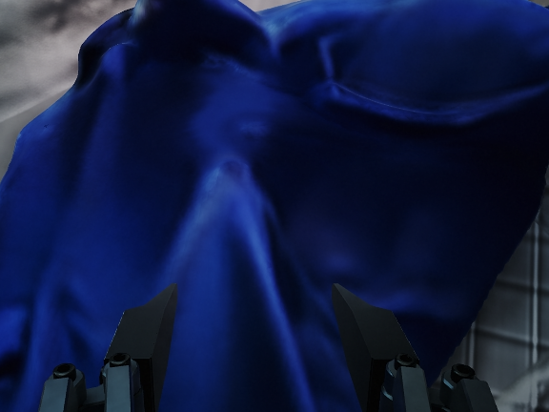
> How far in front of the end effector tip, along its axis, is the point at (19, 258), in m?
0.081 m.
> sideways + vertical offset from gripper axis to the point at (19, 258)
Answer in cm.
12.7 cm to the left, 2.4 cm down.
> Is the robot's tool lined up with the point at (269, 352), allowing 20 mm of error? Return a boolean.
False
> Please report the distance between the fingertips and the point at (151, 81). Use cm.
19.9 cm.
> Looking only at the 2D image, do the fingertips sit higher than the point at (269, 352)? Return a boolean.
True.
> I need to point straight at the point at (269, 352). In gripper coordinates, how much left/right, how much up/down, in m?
0.007 m to the right, 0.041 m down.
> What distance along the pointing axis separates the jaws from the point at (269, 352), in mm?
18 mm.
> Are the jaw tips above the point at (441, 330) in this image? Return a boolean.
True.
